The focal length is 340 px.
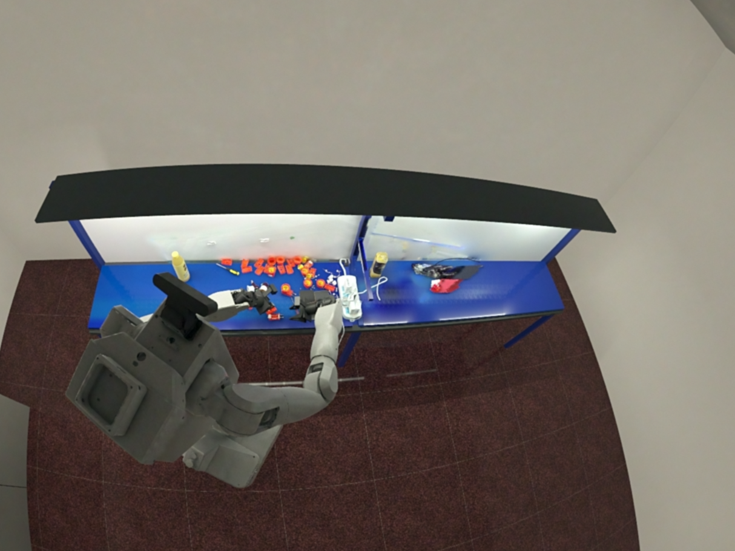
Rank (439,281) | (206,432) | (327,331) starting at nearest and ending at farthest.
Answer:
(206,432) < (327,331) < (439,281)

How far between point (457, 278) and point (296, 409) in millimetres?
1319

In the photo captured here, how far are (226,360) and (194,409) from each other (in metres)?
0.206

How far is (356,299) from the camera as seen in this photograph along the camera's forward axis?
5.679 ft

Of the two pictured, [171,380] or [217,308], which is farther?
[217,308]

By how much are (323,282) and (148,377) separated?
1.183 metres

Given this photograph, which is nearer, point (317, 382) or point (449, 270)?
point (317, 382)

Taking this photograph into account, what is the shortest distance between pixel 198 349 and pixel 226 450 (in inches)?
41.42

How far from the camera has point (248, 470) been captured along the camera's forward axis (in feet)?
4.961

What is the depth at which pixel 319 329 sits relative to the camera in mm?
1356

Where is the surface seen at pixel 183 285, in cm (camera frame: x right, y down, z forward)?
(-42.7, 2.4, 71.7)

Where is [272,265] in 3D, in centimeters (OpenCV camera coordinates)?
(-49.2, -5.3, 173.8)

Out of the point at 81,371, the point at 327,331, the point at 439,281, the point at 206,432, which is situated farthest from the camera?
the point at 439,281

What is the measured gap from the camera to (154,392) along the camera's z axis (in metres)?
0.586

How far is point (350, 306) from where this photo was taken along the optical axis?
5.409ft

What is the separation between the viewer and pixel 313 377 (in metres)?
1.160

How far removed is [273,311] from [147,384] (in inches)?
40.39

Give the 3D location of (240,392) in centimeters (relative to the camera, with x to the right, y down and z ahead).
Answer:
(-31.6, 29.3, 78.4)

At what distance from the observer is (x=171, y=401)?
59.0 cm

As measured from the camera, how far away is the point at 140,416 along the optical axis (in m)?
0.559

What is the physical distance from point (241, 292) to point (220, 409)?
2.222ft

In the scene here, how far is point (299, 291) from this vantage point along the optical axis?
67.15 inches

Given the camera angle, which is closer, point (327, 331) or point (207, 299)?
point (207, 299)
